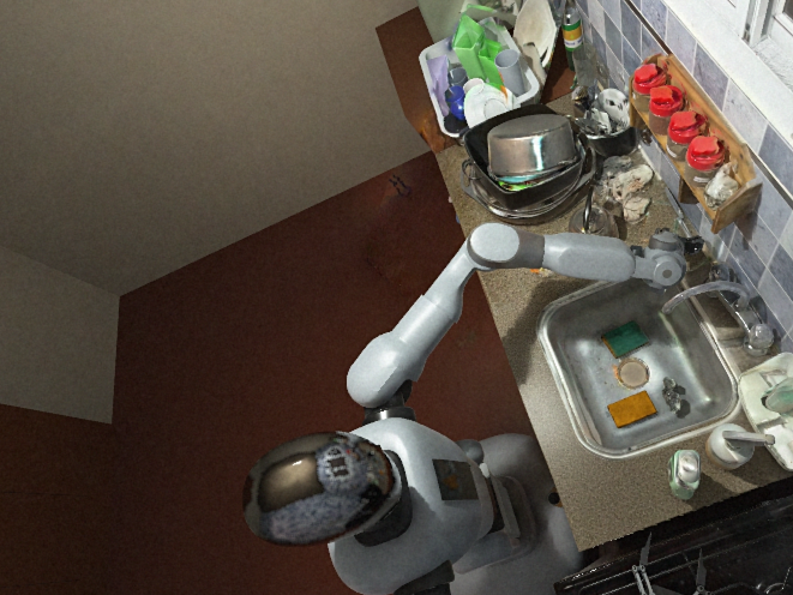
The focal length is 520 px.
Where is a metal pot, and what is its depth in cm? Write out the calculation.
Location: (538, 154)
Edge pixels: (488, 153), (573, 137)
Span in the image = sqrt((573 - 488)**2 + (153 - 137)**2) = 86 px
Physical span ~ 23.7 cm
Depth = focal length * physical span / span in the image = 520 * 23.7 / 86 = 143.3 cm
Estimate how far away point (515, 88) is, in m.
1.642
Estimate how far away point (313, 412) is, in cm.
248.3
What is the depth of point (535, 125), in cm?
143.5
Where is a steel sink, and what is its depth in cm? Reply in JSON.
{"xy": [716, 374], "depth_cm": 126.7}
